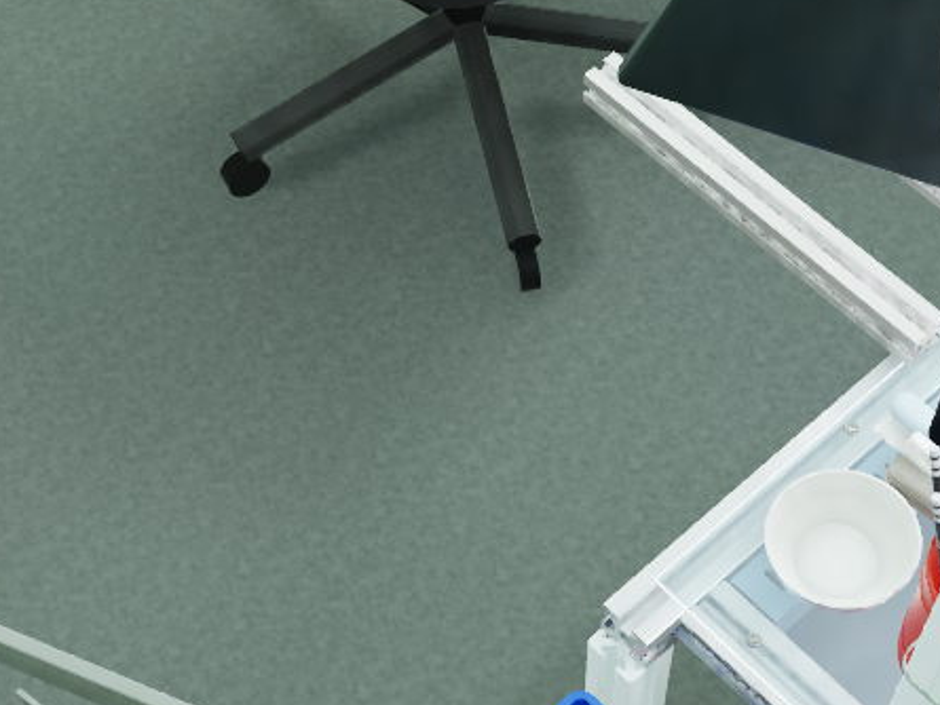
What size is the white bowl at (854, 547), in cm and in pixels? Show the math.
Real size ≈ 9.1 cm
Opposite edges: (788, 485), (895, 592)
Size in the image = √((895 − 788)² + (592 − 485)²) = 151 px
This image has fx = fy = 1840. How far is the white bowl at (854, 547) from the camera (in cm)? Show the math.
Distance from the camera = focal length × real size ÷ size in the image = 1840 × 9.1 ÷ 151 = 110.9 cm
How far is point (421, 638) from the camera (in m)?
1.964
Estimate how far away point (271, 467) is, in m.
2.063
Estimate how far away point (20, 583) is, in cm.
201.5
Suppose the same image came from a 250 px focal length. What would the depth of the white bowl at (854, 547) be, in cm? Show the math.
Distance from the camera = focal length × real size ÷ size in the image = 250 × 9.1 ÷ 151 = 15.1 cm
